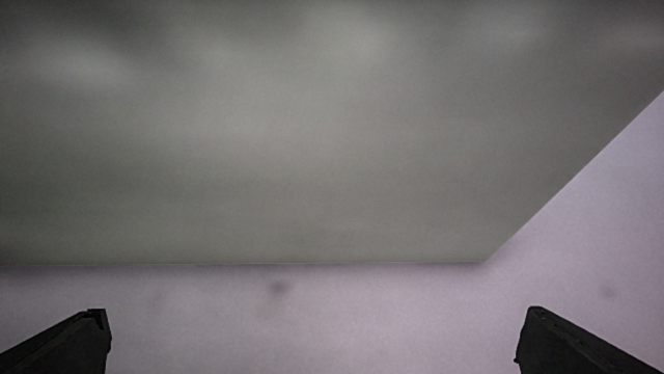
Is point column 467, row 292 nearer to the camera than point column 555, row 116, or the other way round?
Point column 555, row 116

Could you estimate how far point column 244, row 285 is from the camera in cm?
~19.0 centimetres

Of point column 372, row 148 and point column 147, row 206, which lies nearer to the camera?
Point column 372, row 148

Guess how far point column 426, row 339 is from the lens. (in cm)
~18.6 centimetres

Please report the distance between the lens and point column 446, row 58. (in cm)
~9.9 centimetres

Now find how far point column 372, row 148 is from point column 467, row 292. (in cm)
~10.7 centimetres

